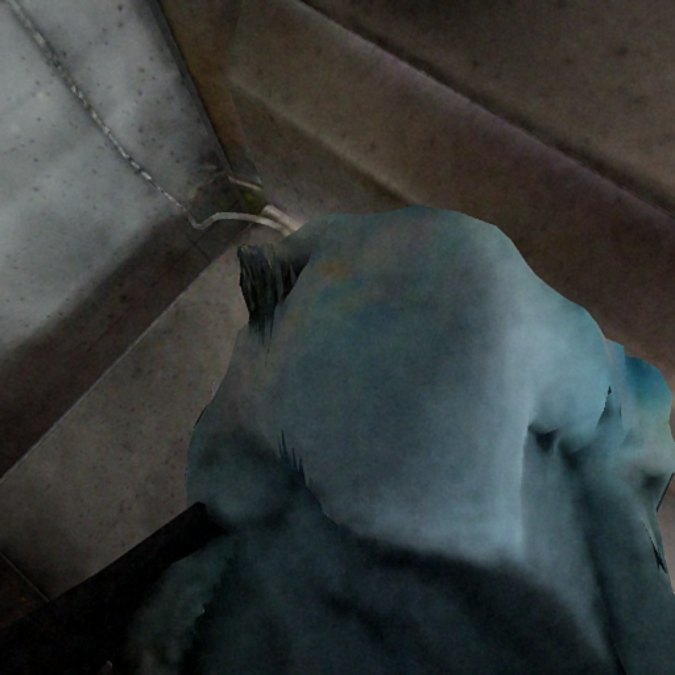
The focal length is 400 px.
How far off is the white power cord located at (244, 216) from whoever took this picture in mm? Format: JSON
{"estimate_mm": 329}

What depth would a depth sensor at the camera report for point (185, 335) in mm? Format: JSON
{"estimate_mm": 309}

what depth is point (194, 40) at
In mm, please. Format: JSON
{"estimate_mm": 287}

whats closer to the camera point (485, 181) or point (402, 651)
Format: JSON
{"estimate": "point (402, 651)"}

